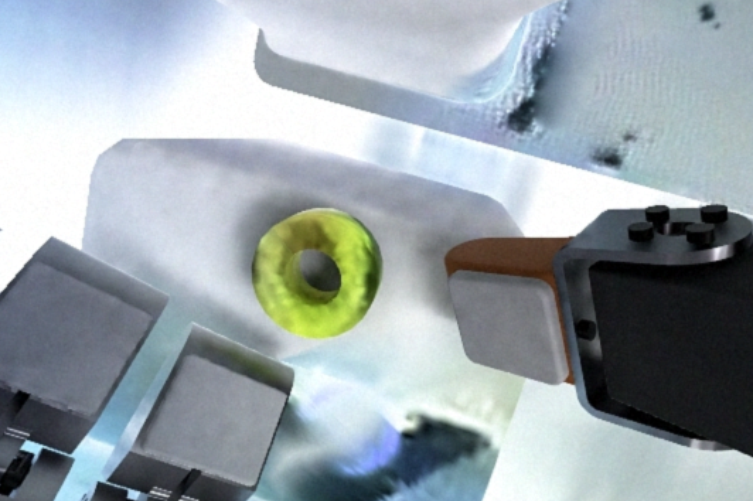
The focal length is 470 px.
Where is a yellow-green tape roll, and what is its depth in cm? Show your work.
Position in the image: (314, 317)
Edges: (260, 303), (377, 244)
Span in the image = sqrt((377 - 260)^2 + (303 - 244)^2) = 131 px
Actual span ≈ 3.3 cm
Distance from the camera = focal length * actual span / span in the image = 470 * 3.3 / 131 = 11.8 cm
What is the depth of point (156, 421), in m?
0.097
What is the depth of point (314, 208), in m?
0.123
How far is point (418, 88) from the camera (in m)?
0.234
